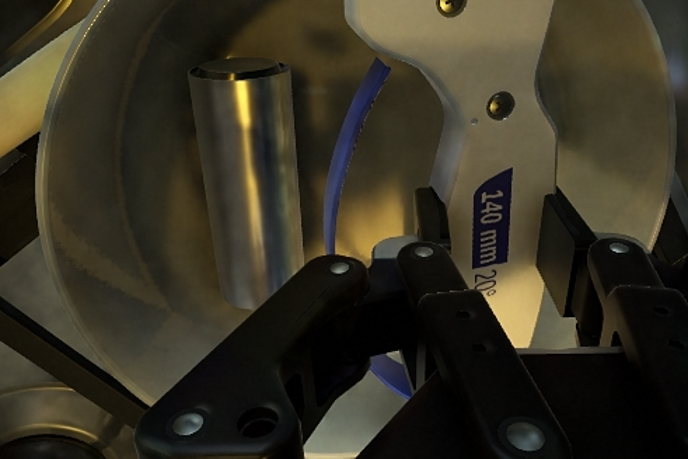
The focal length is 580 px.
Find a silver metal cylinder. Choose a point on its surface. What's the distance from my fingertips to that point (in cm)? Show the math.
Where the fingertips would meet: at (483, 215), depth ≈ 17.3 cm
Silver metal cylinder: at (245, 156), depth ≈ 17.5 cm
Ahead = object depth − fingertip depth = 17.5 − 17.3 = 0.2 cm
Right of the fingertips ≈ -7.1 cm
Down from the fingertips ≈ -1.8 cm
Total distance = √(ahead² + right² + down²) = √(0.2² + (-7.1)² + (-1.8)²) = 7.3 cm
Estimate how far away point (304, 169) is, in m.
0.213
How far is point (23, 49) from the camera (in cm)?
25.7
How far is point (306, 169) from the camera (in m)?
0.213
